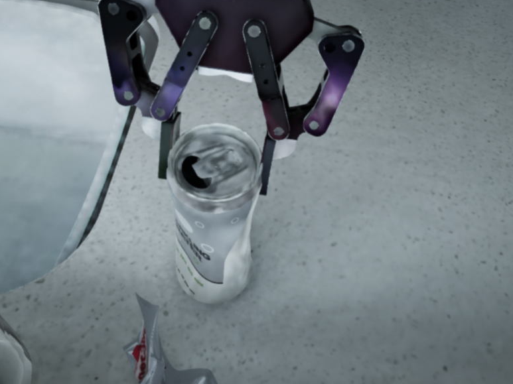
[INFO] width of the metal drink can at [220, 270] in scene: 4.9 centimetres
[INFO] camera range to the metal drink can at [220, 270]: 36.7 centimetres
